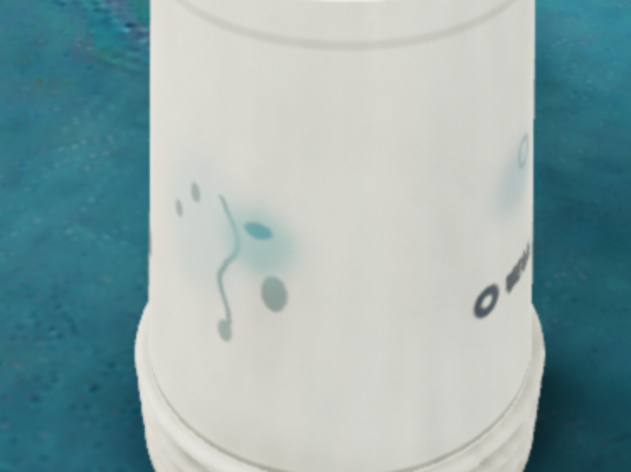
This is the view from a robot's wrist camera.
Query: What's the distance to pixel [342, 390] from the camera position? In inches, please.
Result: 7.7 in
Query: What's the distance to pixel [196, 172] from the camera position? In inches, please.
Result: 7.2 in
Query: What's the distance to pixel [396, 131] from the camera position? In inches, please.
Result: 6.7 in
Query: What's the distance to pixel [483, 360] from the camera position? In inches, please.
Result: 8.0 in
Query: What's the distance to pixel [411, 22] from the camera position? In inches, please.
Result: 6.3 in
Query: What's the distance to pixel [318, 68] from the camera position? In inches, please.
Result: 6.4 in
